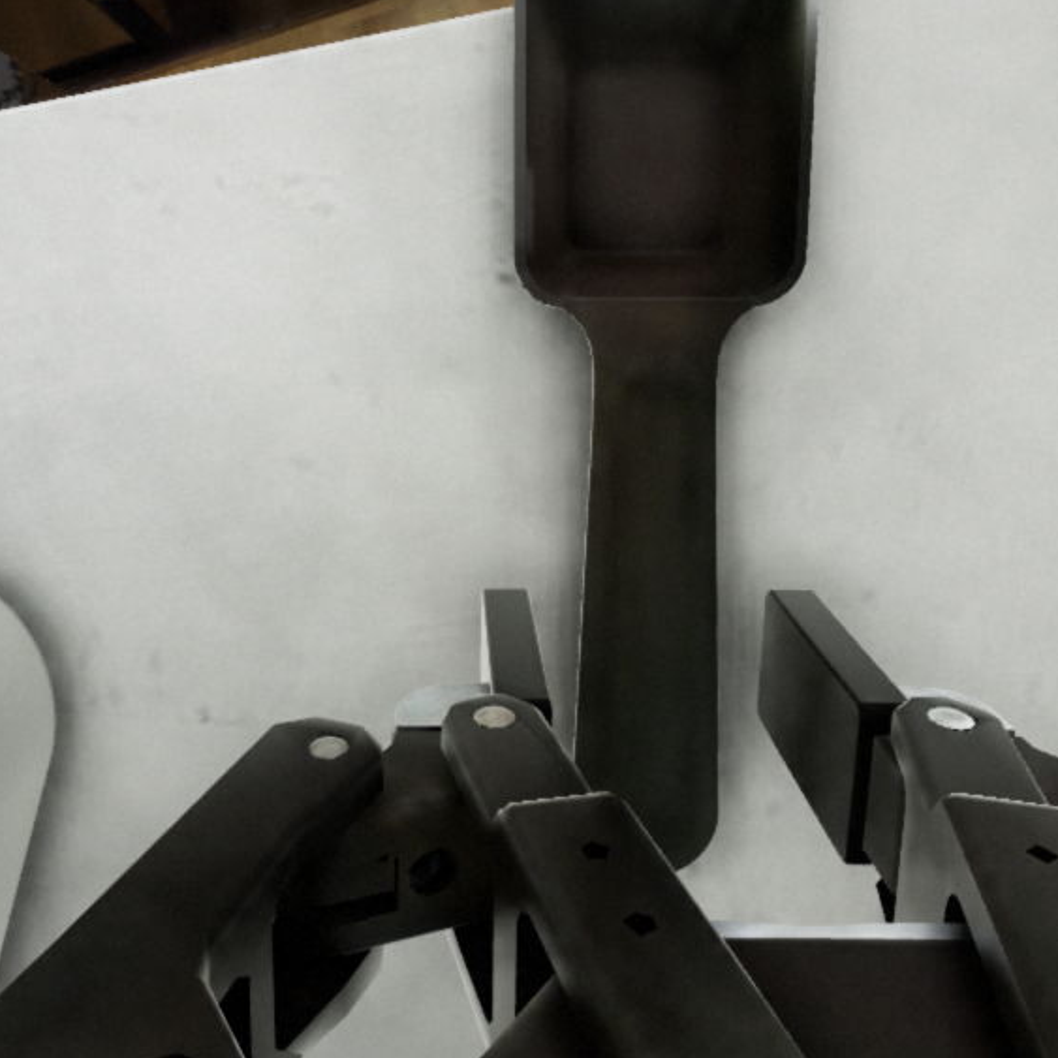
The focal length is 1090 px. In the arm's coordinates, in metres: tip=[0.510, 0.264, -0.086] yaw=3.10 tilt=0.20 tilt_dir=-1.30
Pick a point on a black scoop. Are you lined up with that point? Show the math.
Black scoop: pixel (660, 256)
Where the gripper would land: (633, 630)
Error right in the image ≈ 0.004 m
Error up in the image ≈ 0.061 m
Image right, in the arm's axes = (cos(yaw), sin(yaw)) = (cos(3.10), sin(3.10)) = (-0.999, 0.042)
Image up, in the arm's axes = (-sin(yaw), cos(yaw)) = (-0.042, -0.999)
Move = error right × image right + error up × image up = 0.004 × (-0.999, 0.042) + 0.061 × (-0.042, -0.999) = (-0.007, -0.061) m
Target = tip + move = (0.510, 0.264) + (-0.007, -0.061) = (0.503, 0.203) m
Distance to move = √((-0.007)² + (-0.061)²) = 0.061 m
Lined up (within 0.02 m)? 0.061 ≥ 0.02, so no
